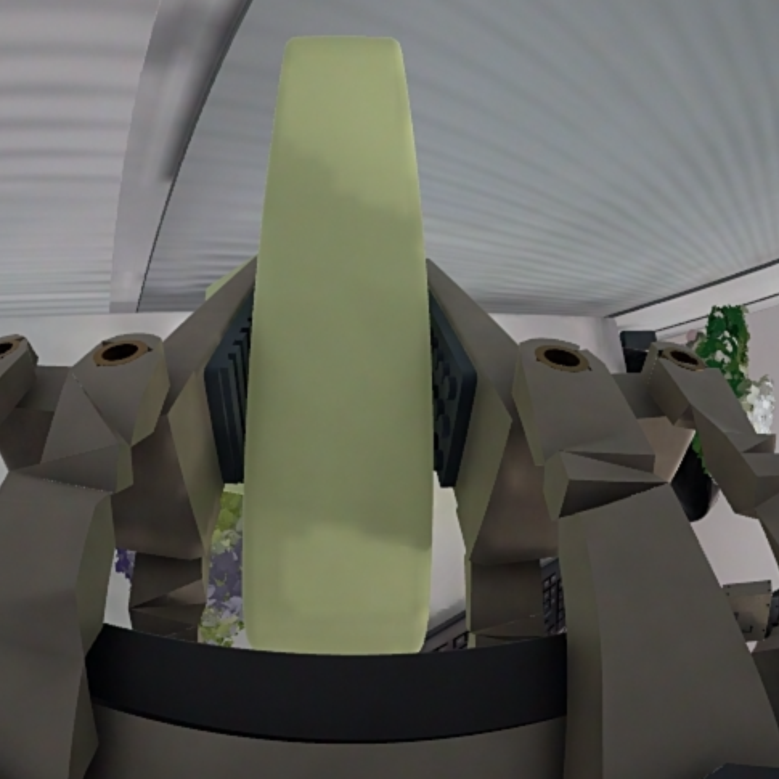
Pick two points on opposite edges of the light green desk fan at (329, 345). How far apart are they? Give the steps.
Real span ≈ 2.6 cm
Edge pixels: (250, 350), (430, 340)
Span in the image = √((430 − 250)² + (350 − 340)²) = 180 px
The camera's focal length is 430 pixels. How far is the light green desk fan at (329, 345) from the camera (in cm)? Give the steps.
Depth = focal length × real span ÷ span in the image = 430 × 2.6 ÷ 180 = 6.2 cm
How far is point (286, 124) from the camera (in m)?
0.072
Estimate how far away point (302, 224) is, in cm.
6.6
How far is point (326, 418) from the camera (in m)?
0.058
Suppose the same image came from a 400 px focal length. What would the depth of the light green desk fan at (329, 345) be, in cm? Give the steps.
Depth = focal length × real span ÷ span in the image = 400 × 2.6 ÷ 180 = 5.8 cm
